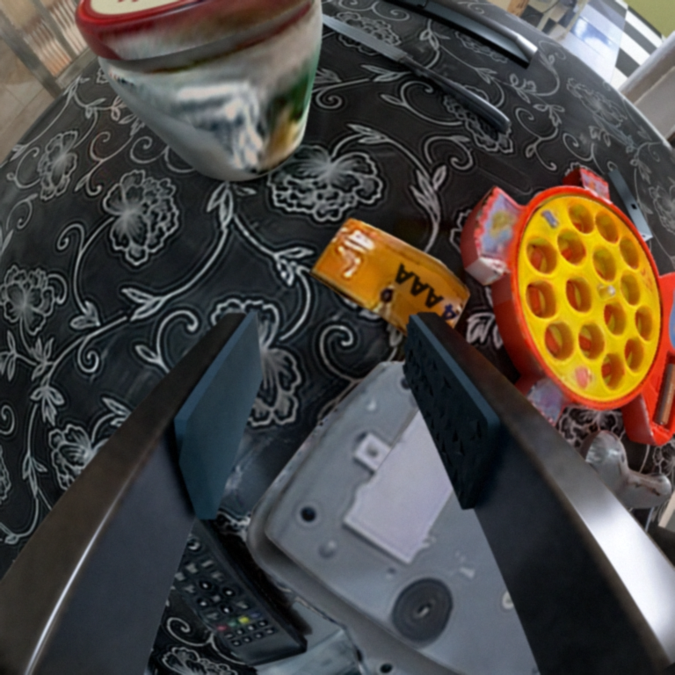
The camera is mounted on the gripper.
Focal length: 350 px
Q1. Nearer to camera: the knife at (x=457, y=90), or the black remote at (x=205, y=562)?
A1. the black remote

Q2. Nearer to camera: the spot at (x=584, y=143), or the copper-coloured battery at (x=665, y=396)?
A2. the copper-coloured battery at (x=665, y=396)

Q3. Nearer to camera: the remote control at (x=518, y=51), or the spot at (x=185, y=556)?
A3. the spot at (x=185, y=556)

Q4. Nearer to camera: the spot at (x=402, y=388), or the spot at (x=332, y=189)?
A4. the spot at (x=402, y=388)

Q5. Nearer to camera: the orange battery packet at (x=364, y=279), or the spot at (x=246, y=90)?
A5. the spot at (x=246, y=90)

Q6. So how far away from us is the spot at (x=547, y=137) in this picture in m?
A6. 0.214 m

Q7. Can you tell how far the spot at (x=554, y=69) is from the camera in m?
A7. 0.227 m

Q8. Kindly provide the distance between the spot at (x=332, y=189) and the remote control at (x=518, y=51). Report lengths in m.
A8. 0.237 m

